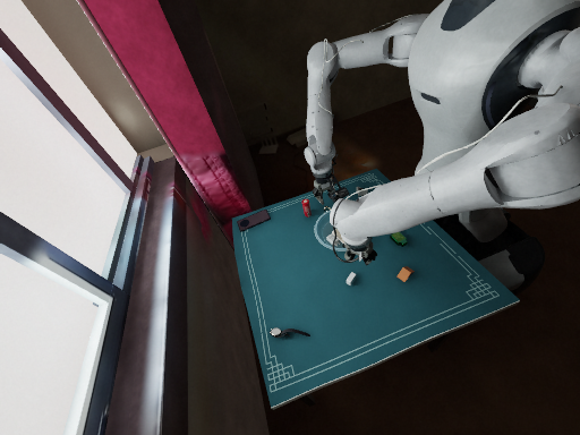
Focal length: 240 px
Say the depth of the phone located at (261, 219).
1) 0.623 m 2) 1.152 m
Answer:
2
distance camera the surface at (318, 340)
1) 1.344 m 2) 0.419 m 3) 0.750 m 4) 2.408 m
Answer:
3
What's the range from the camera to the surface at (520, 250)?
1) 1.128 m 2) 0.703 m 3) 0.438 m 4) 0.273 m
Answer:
1
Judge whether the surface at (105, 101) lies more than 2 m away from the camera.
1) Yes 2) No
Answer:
2
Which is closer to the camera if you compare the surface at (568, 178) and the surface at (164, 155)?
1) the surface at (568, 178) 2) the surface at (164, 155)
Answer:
1
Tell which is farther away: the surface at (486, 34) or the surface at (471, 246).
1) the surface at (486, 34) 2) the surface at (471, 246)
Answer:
2
